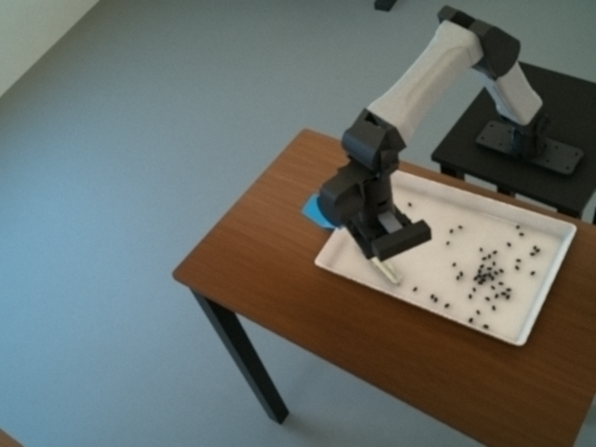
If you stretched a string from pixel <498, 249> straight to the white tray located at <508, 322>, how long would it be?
15cm
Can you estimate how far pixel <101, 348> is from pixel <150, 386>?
24cm
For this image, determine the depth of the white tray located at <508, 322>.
116cm
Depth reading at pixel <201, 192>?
252cm
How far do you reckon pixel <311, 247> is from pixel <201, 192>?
124cm
